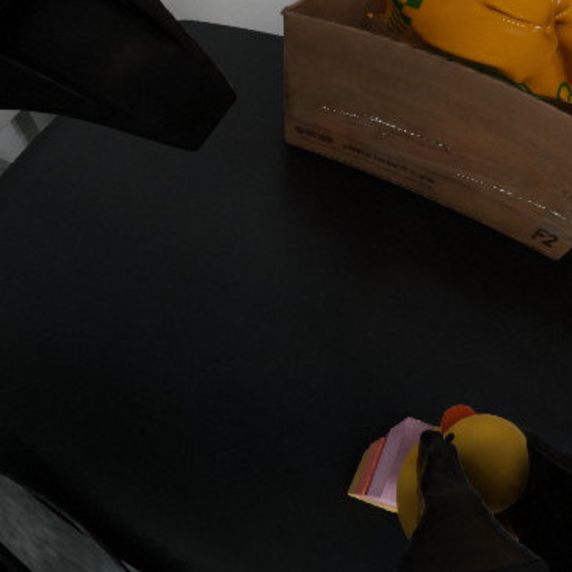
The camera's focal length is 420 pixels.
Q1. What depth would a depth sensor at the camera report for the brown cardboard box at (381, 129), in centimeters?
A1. 33.2 cm

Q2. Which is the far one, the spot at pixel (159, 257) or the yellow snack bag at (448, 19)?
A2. the spot at pixel (159, 257)

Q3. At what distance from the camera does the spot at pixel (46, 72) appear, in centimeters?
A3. 7.8 cm

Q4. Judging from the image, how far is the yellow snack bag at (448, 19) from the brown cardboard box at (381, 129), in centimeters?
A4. 12.3 cm

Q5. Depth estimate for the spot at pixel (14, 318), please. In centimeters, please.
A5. 32.5 cm

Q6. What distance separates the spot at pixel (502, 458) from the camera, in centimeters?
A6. 8.6 cm

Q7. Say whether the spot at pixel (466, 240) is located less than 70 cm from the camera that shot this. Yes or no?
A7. yes

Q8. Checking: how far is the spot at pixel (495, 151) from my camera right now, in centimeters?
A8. 28.7 cm

